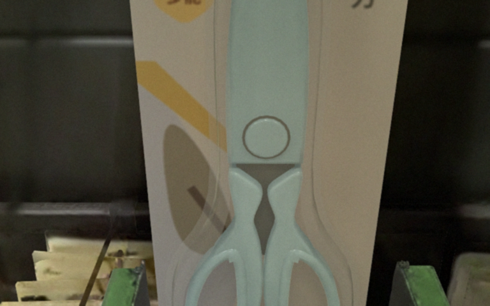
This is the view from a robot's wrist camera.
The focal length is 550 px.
the surface at 43,274 ahead of fingertips along the gripper's axis (m): 0.296
Vertical direction from the tool axis to the surface at 200,97 in wrist view: up
fingertip plane to the surface at 326,176 (m): 0.086
the surface at 200,97 forward distance from tips along the tool axis (m): 0.086
the surface at 200,97 offset from gripper (L/R) (m; use signs: + is right): -0.023
the surface at 43,274 lateral side vs the fingertips: left
the surface at 326,176 lateral offset from the fingertips (m; positive means right): 0.027
